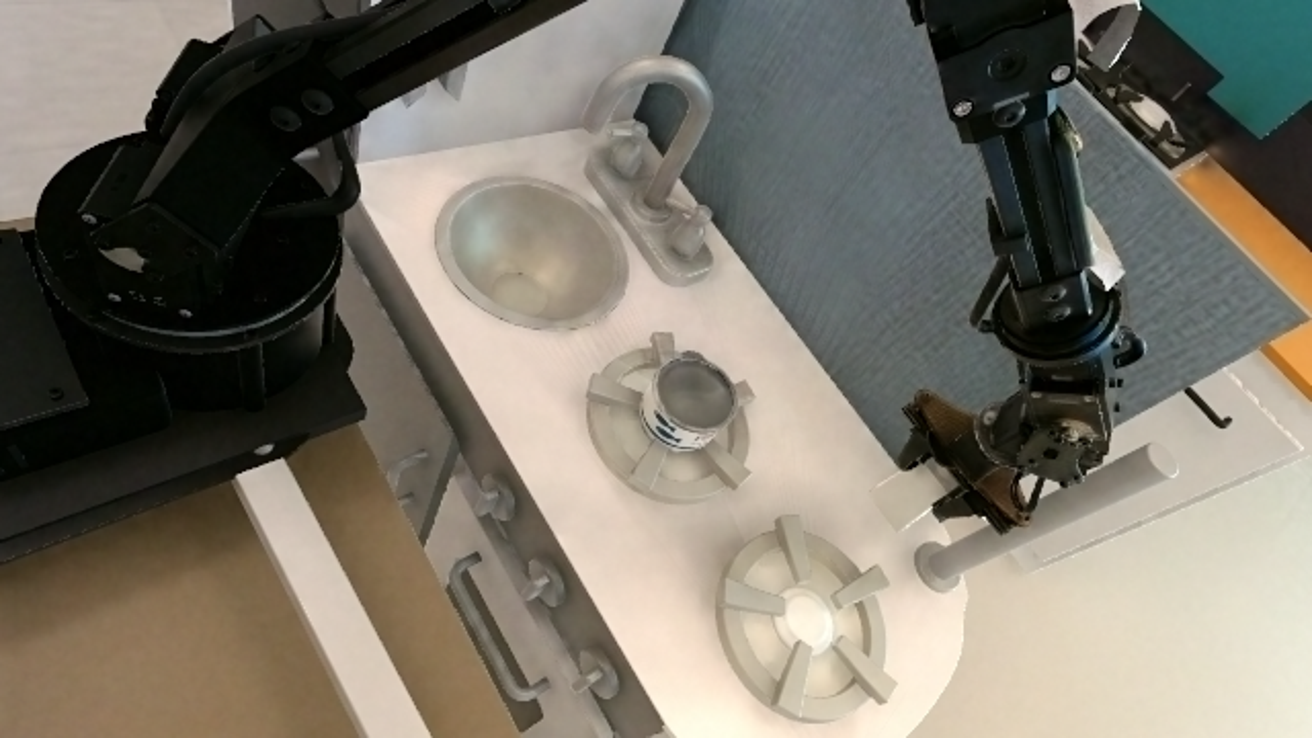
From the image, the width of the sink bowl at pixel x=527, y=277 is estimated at 162 millimetres.
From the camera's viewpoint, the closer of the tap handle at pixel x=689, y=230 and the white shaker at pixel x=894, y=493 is the white shaker.
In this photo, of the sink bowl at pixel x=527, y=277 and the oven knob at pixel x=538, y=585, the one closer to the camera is the oven knob.
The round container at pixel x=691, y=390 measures 71 millimetres across.
